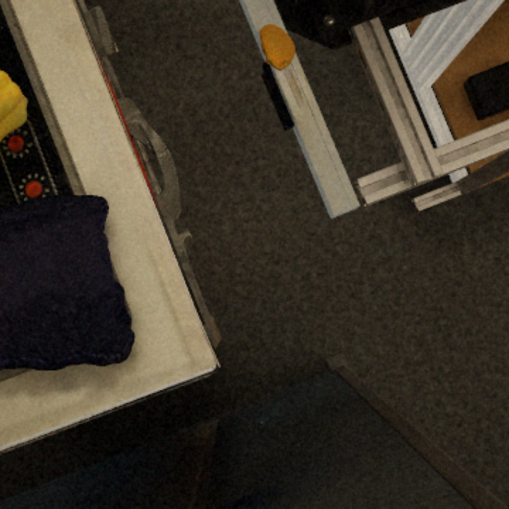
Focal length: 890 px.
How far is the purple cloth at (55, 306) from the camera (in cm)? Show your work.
Real size ≈ 12.2 cm
Opposite edges: (35, 198), (66, 366)
Size in the image = √((66 - 35)² + (366 - 198)²) = 171 px
Depth = focal length · real size / size in the image = 890 · 12.2 / 171 = 63.5 cm
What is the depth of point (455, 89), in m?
1.25
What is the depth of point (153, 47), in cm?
135.9
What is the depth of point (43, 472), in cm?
132.3
